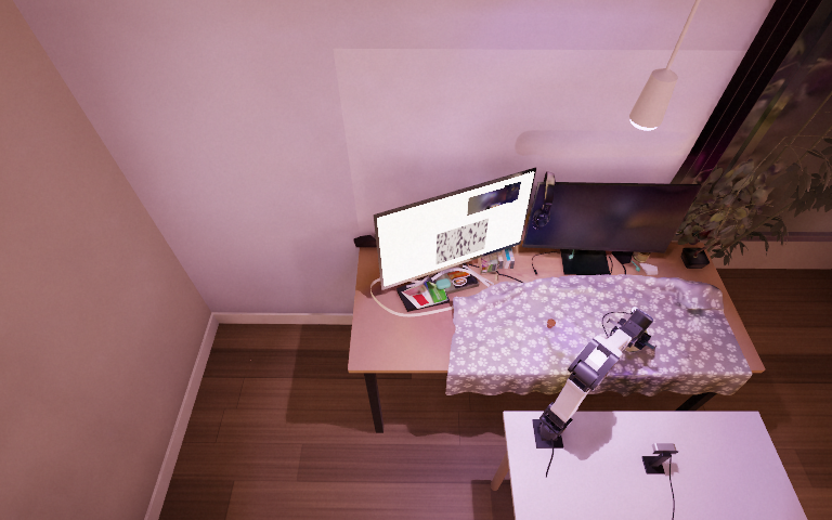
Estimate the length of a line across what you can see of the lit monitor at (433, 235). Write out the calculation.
Actual span ~ 61.5 cm
Edge pixels: (377, 252), (528, 208)
Span in pixels = sqrt((528 - 377)**2 + (252 - 208)**2) = 157 px
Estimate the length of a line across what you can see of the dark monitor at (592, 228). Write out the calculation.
Actual span ~ 58.9 cm
Edge pixels: (526, 227), (677, 230)
Span in pixels = sqrt((677 - 526)**2 + (230 - 227)**2) = 151 px
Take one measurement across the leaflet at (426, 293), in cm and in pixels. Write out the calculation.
Actual span ~ 14.5 cm
Edge pixels: (408, 299), (441, 289)
Span in pixels = sqrt((441 - 408)**2 + (299 - 289)**2) = 34 px
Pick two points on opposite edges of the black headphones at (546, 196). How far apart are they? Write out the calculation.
Actual span ~ 20.8 cm
Edge pixels: (539, 226), (553, 174)
Span in pixels = sqrt((553 - 539)**2 + (226 - 174)**2) = 54 px
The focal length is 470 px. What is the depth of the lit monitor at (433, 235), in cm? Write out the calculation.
Depth = focal length * actual span / span in pixels = 470 * 61.5 / 157 = 184.1 cm
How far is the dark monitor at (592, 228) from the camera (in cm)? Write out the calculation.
Depth = focal length * actual span / span in pixels = 470 * 58.9 / 151 = 183.3 cm
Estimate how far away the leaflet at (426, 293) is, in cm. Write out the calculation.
Depth = focal length * actual span / span in pixels = 470 * 14.5 / 34 = 200.4 cm
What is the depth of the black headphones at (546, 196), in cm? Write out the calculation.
Depth = focal length * actual span / span in pixels = 470 * 20.8 / 54 = 181.0 cm
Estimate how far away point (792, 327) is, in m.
2.726
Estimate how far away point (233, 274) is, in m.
2.392
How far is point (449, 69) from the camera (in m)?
1.511
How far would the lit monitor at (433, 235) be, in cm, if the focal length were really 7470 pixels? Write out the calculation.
Depth = focal length * actual span / span in pixels = 7470 * 61.5 / 157 = 2926.1 cm
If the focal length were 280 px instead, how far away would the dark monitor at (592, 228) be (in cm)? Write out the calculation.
Depth = focal length * actual span / span in pixels = 280 * 58.9 / 151 = 109.2 cm
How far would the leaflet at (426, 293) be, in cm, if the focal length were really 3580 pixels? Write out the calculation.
Depth = focal length * actual span / span in pixels = 3580 * 14.5 / 34 = 1526.8 cm
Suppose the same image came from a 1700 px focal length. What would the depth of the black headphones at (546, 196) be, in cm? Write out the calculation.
Depth = focal length * actual span / span in pixels = 1700 * 20.8 / 54 = 654.8 cm
